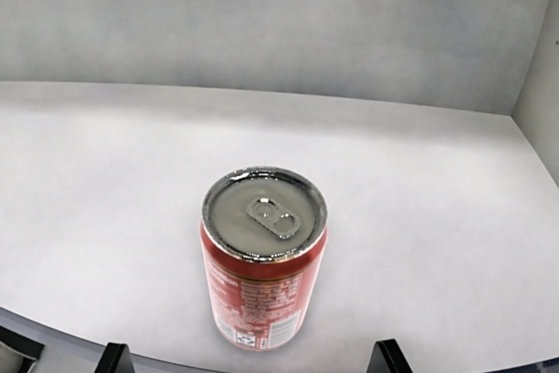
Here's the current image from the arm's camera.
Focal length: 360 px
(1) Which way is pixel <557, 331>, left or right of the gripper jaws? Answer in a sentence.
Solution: Relative to the end effector, pixel <557, 331> falls on the right.
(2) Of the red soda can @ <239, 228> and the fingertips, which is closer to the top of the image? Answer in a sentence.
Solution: The red soda can @ <239, 228> is closer to the top edge than the fingertips.
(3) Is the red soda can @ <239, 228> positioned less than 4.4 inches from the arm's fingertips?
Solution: Yep
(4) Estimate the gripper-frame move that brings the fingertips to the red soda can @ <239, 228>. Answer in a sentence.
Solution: The TCP reaches the red soda can @ <239, 228> after a tool-frame translation of 0.2 inches left, 1.3 inches up and 1.3 inches forward.
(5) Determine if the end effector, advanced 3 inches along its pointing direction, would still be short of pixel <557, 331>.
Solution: Nope
